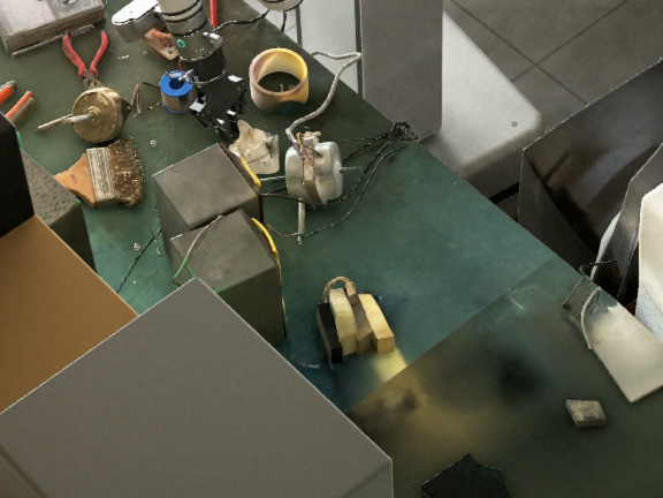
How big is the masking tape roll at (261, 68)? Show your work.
Actual size ≈ 9.9 cm
Edge pixels: (279, 48), (279, 114)
Size in pixels = 114 − 48 = 66 px
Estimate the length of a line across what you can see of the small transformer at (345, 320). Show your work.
Actual size ≈ 8.5 cm
Edge pixels: (319, 329), (380, 309)
Size in pixels = √((380 − 319)² + (329 − 309)²) = 64 px
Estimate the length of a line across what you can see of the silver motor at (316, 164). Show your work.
Actual size ≈ 9.2 cm
Edge pixels: (295, 198), (331, 142)
Size in pixels = √((331 − 295)² + (198 − 142)²) = 67 px
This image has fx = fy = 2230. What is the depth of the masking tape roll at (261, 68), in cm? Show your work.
Distance = focal length × actual size / size in pixels = 2230 × 9.9 / 66 = 334.5 cm
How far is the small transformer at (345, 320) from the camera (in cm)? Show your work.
Distance = focal length × actual size / size in pixels = 2230 × 8.5 / 64 = 296.2 cm
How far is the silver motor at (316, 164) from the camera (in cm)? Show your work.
Distance = focal length × actual size / size in pixels = 2230 × 9.2 / 67 = 306.2 cm
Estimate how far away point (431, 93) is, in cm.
375.1
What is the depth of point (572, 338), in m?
2.933
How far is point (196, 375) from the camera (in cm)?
163.6
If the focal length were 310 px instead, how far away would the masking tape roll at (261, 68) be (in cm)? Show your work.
Distance = focal length × actual size / size in pixels = 310 × 9.9 / 66 = 46.5 cm
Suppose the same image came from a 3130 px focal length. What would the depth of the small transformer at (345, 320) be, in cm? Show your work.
Distance = focal length × actual size / size in pixels = 3130 × 8.5 / 64 = 415.7 cm
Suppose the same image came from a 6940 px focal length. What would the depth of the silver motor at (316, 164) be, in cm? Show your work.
Distance = focal length × actual size / size in pixels = 6940 × 9.2 / 67 = 953.0 cm
